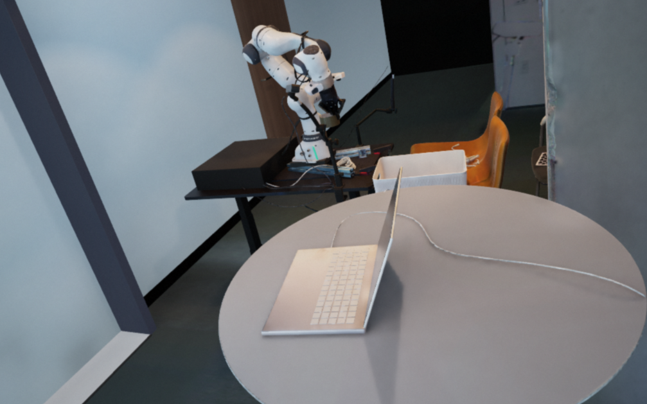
As the crow flies, the laptop at pixel (x=306, y=307) to the surface at (x=459, y=296) is 31.3 cm.
The distance from the camera to the laptop at pixel (x=306, y=307) is 102.3 cm.
In the comparison between the surface at (x=459, y=296) and the surface at (x=356, y=223), the closer to the camera is the surface at (x=459, y=296).
Along the camera's viewing axis, the surface at (x=277, y=379) is 87.2 cm out.
Between the surface at (x=252, y=174) and the surface at (x=448, y=309), the one more in the foreground is the surface at (x=448, y=309).
The camera's distance to the surface at (x=315, y=171) comes out to 254.0 cm.
From the look of it, the surface at (x=288, y=69) is 243.6 cm from the camera.
The real-world distance between the surface at (x=356, y=223) and the surface at (x=252, y=174) is approximately 128.5 cm.
